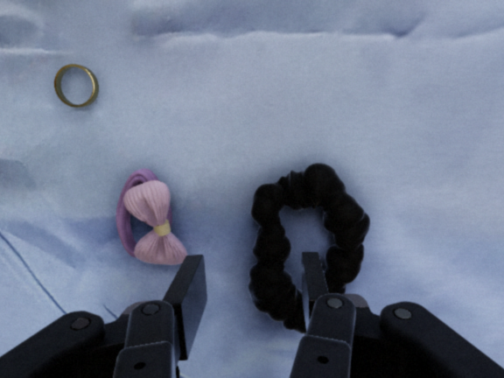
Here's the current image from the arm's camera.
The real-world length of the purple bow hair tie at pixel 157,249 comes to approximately 5.1 cm.
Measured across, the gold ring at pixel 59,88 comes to 2.4 cm.
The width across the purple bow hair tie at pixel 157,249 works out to 3.0 cm.
